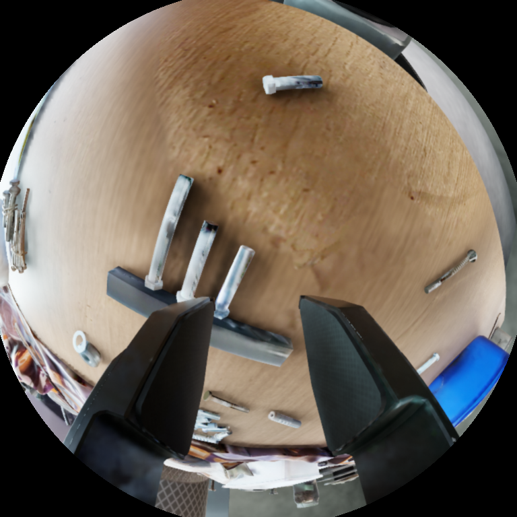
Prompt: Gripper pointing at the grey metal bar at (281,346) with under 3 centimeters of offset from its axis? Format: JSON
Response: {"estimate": false}

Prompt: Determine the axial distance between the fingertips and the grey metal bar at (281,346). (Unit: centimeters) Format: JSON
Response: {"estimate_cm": 1.7}

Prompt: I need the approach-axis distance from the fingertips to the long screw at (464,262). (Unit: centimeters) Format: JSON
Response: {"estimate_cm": 2.7}

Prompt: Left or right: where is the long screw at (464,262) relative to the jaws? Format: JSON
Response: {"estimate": "right"}

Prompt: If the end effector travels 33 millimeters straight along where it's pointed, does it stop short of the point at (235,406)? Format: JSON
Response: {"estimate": false}

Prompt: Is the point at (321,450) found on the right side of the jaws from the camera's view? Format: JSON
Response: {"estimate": true}

